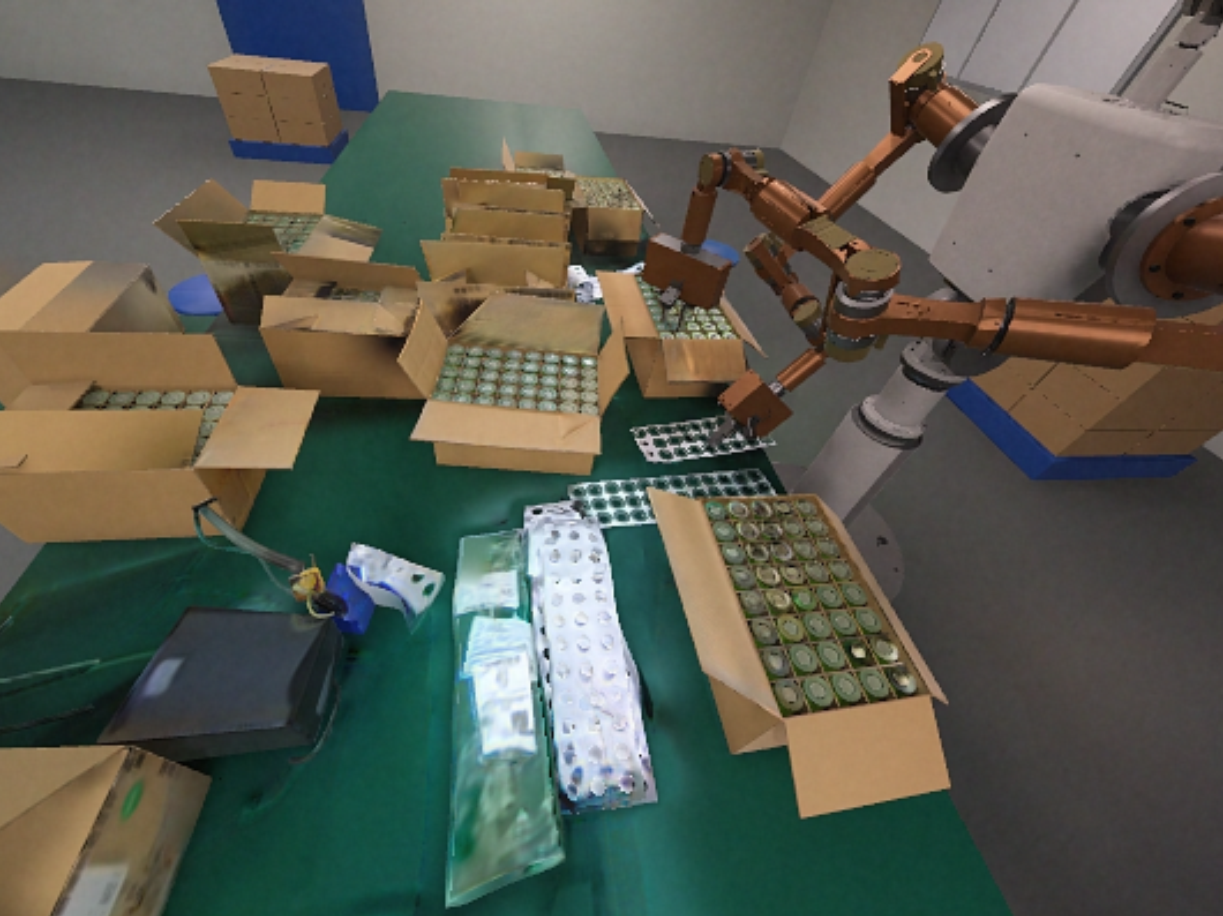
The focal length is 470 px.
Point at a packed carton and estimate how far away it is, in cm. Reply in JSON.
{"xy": [125, 483], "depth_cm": 64.4}
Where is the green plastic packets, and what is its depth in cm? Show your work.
Location: (490, 691)
Edge pixels: (452, 717), (548, 717)
Size in the image = 548 - 452 = 96 px
Actual size ≈ 12.0 cm
Distance = focal length × actual size / size in the image = 470 × 12.0 / 96 = 58.8 cm
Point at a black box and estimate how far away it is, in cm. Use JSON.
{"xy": [234, 684], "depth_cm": 52.2}
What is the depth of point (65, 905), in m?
0.362
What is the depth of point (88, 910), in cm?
38.1
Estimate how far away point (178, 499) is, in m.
0.679
